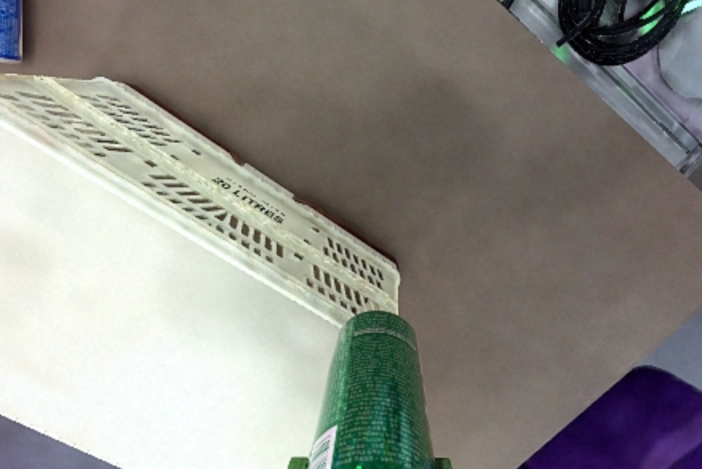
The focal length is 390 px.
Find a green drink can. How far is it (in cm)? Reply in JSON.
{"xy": [384, 402], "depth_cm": 15.7}
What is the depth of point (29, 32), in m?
0.409
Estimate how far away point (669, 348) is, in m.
1.585
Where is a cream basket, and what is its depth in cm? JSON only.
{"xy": [87, 341], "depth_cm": 30.1}
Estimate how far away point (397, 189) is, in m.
0.469
